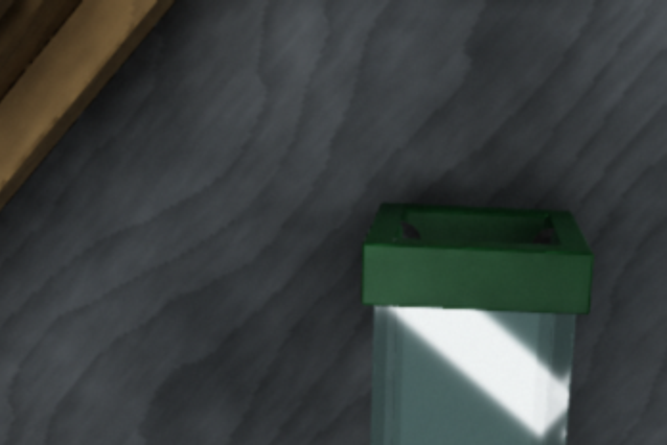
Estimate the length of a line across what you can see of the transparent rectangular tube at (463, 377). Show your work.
Real span: about 2.1 cm
Edges: (371, 377), (570, 377)
Span in pixels = 570 - 371 = 199 px
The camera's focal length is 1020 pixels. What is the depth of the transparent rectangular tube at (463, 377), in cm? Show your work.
Distance from the camera = focal length * real span / span in pixels = 1020 * 2.1 / 199 = 10.8 cm
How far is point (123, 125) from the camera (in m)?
0.121
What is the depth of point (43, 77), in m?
0.091
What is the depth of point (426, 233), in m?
0.121
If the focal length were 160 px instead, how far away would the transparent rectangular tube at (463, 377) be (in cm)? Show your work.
Distance from the camera = focal length * real span / span in pixels = 160 * 2.1 / 199 = 1.7 cm
